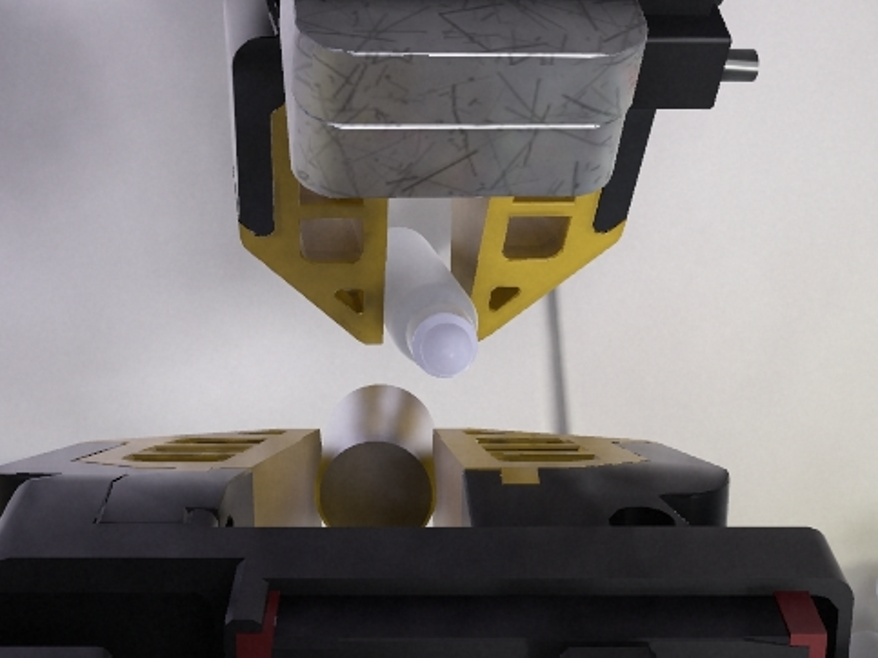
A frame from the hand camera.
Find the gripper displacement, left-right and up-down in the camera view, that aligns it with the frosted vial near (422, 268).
right: 6 mm; up: 4 mm

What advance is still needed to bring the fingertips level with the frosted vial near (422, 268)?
73 mm

